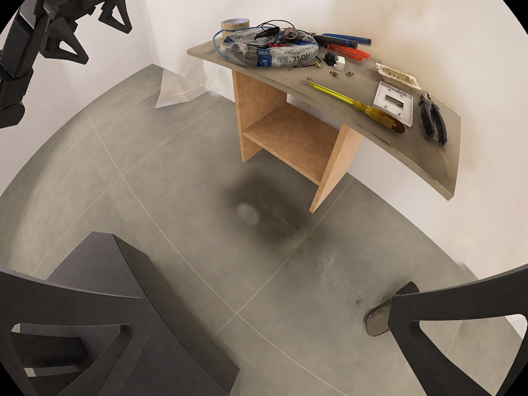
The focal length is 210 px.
What's the fingertip-to-target distance if the target is the yellow screwdriver?
approximately 0.346 m
What's the fingertip-to-target distance if the target is the surface at <164, 322>?
approximately 0.433 m
What's the fingertip-to-target distance if the target is the surface at <453, 164>?
approximately 0.416 m
What's the fingertip-to-target distance if the target is the surface at <450, 163>?
approximately 0.410 m
